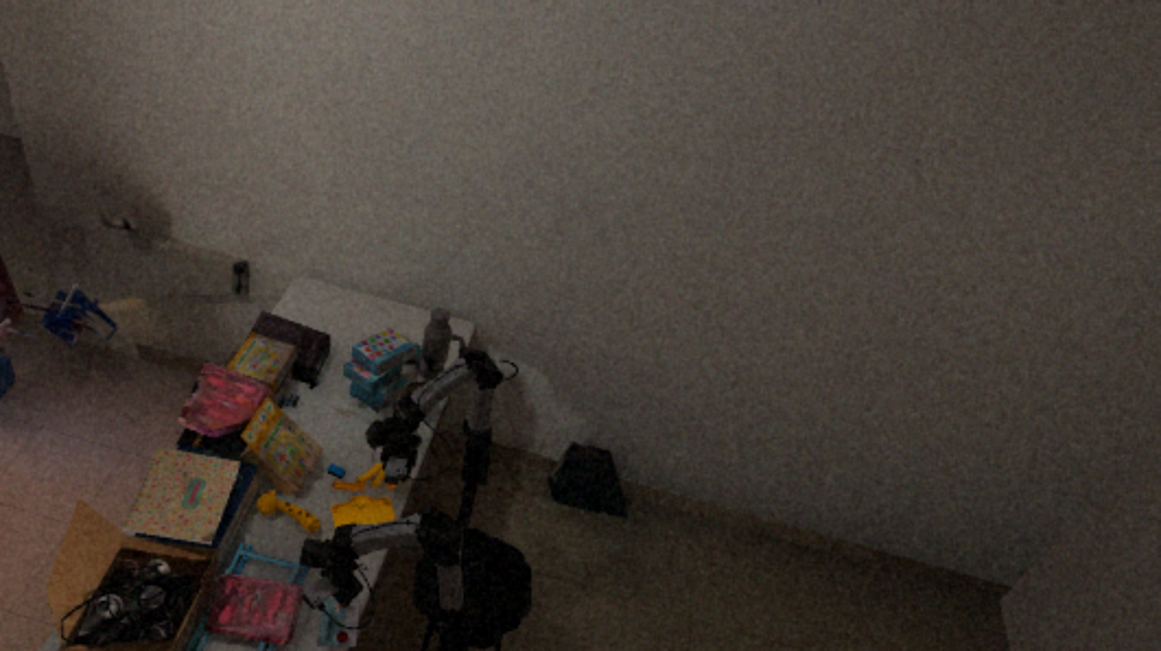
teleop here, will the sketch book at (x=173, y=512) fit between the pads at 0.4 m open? Yes
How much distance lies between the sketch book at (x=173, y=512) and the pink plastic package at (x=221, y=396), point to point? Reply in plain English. 0.42 m
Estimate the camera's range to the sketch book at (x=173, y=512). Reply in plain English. Close to 2.29 m.
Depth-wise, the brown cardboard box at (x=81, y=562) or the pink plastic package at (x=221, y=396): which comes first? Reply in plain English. Going with the brown cardboard box.
